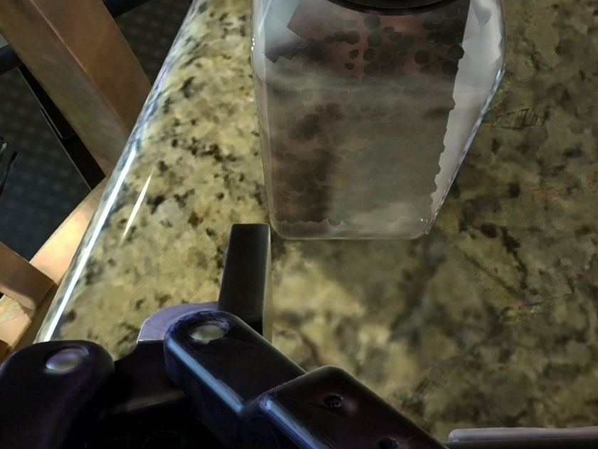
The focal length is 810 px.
Point (345, 256): left or right of the hand? left
Does point (74, 5) lie on the left-hand or right-hand side of the gripper? left
Up or down in the image to point at point (74, 5)? up
Which vertical adjustment, up or down in the camera picture, aims the jaws straight at point (345, 256)? down
Robot, how far forward along the approach axis is point (74, 5) from your fingertips (centimeters)? 23.4 centimetres
distance from camera to point (345, 256) (centimeters)? 27.4 centimetres
